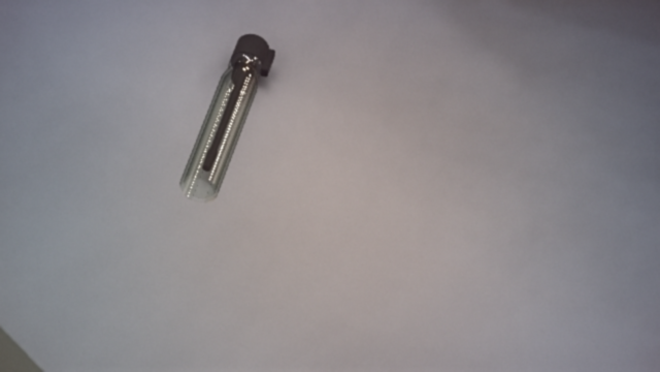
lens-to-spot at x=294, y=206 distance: 53.8 cm
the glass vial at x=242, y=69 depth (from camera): 55.3 cm
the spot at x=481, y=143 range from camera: 55.5 cm
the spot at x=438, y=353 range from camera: 51.4 cm
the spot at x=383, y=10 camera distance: 58.1 cm
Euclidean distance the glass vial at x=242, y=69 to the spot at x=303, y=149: 2.3 cm
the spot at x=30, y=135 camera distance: 54.6 cm
